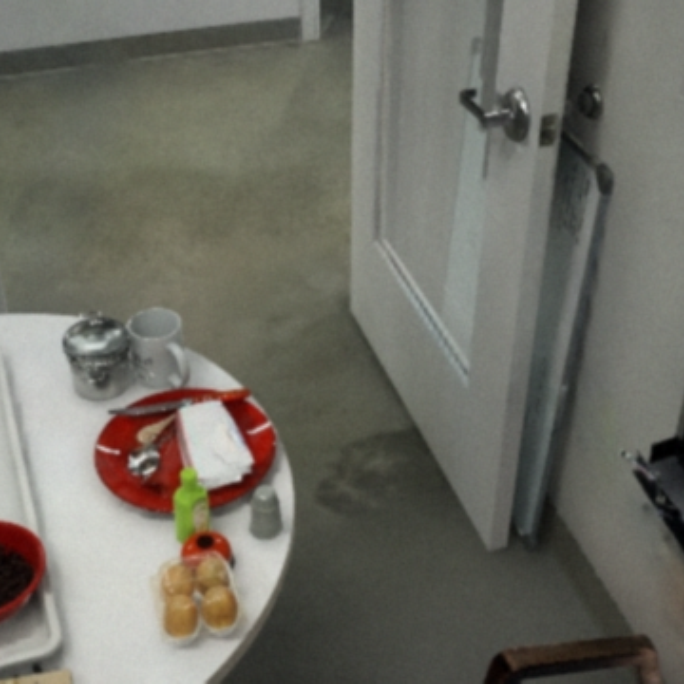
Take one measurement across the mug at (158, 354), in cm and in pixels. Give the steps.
Physical span ≈ 12.6 cm
Endpoints: (153, 308), (163, 389)
Span in the image = √((163 − 153)² + (389 − 308)²) = 82 px
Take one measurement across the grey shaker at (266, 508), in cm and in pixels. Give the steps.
Physical span ≈ 7.7 cm
Endpoints: (266, 484), (266, 539)
Span in the image = 539 − 484 = 55 px
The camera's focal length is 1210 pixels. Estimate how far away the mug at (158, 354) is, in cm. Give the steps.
Distance = focal length × physical span / span in the image = 1210 × 12.6 / 82 = 185.9 cm
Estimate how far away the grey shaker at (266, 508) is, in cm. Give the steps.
Distance = focal length × physical span / span in the image = 1210 × 7.7 / 55 = 169.4 cm
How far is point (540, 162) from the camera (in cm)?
200.9
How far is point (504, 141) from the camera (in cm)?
210.3
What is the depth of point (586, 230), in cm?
214.5
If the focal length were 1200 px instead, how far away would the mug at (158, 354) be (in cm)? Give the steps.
Distance = focal length × physical span / span in the image = 1200 × 12.6 / 82 = 184.4 cm
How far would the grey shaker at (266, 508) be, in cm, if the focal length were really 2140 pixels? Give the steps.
Distance = focal length × physical span / span in the image = 2140 × 7.7 / 55 = 299.6 cm
